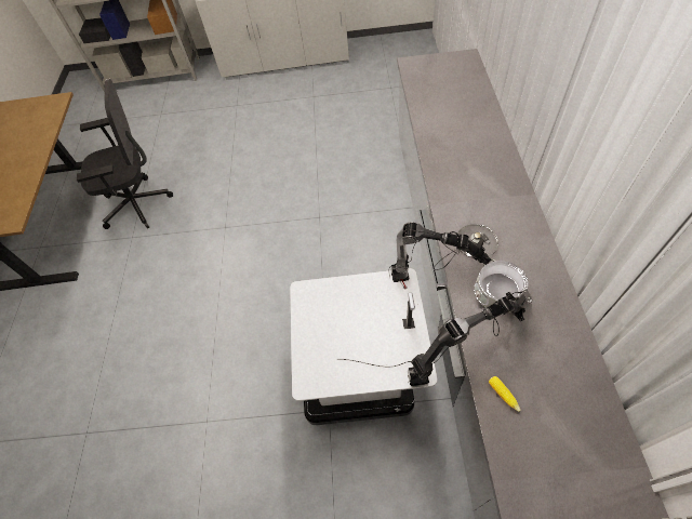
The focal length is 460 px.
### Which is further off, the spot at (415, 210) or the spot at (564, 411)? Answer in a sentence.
From the camera's viewpoint, the farther of the spot at (415, 210) and the spot at (564, 411) is the spot at (415, 210).

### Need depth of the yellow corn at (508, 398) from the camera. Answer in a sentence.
The distance between the lens and the yellow corn at (508, 398) is 2.06 m.

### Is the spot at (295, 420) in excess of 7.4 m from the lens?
No

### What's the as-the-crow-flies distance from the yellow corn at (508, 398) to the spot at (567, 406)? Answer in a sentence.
From the yellow corn at (508, 398) to the spot at (567, 406) it is 0.26 m.

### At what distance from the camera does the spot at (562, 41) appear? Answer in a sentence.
The spot at (562, 41) sits 2.29 m from the camera.

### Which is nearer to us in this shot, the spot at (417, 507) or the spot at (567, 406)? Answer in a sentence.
The spot at (417, 507) and the spot at (567, 406) differ in depth, and the closer of them is the spot at (567, 406).

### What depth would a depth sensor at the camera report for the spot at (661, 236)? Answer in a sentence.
The camera's distance to the spot at (661, 236) comes out to 1.67 m.

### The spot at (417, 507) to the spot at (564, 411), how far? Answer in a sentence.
Taking depth into account, the spot at (417, 507) and the spot at (564, 411) are 1.11 m apart.

